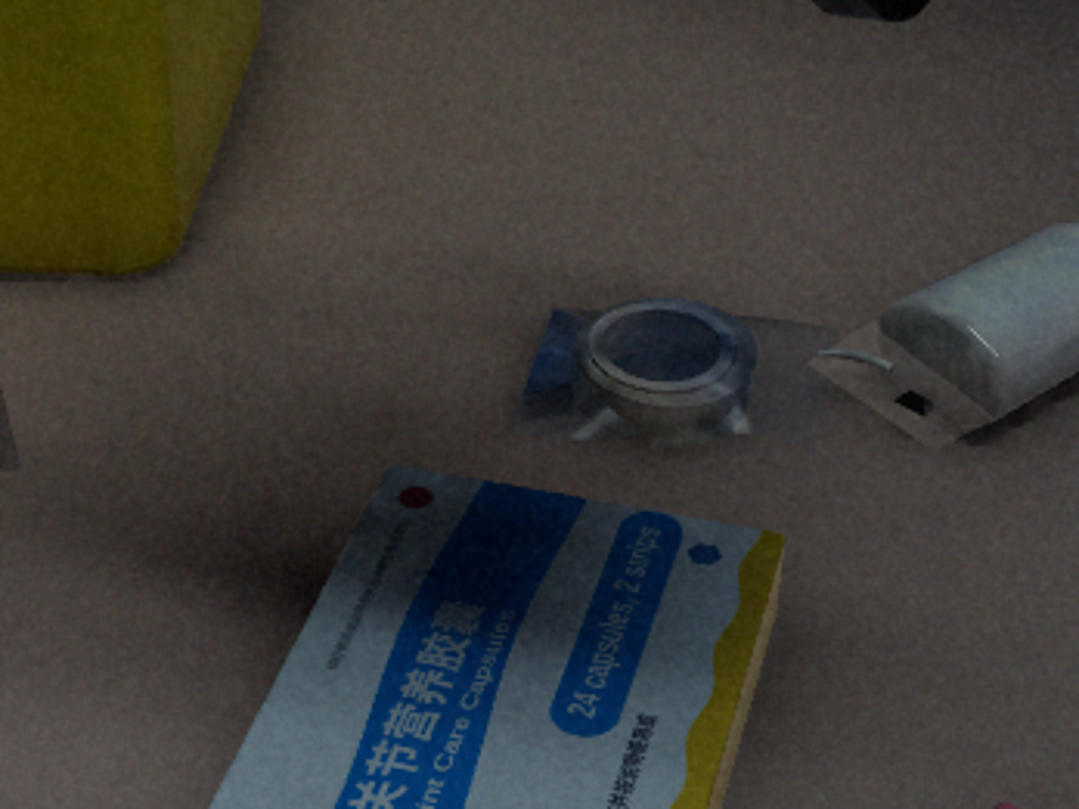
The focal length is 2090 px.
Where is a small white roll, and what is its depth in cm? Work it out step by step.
Position in the image: (990, 330)
Edge pixels: (969, 263), (1043, 393)
Apparent span = sqrt((1043 - 969)**2 + (393 - 263)**2) = 150 px
Physical span ~ 3.4 cm
Depth = focal length * physical span / apparent span = 2090 * 3.4 / 150 = 47.4 cm
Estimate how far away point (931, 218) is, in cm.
52.5
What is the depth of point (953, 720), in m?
0.40
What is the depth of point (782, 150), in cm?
55.2
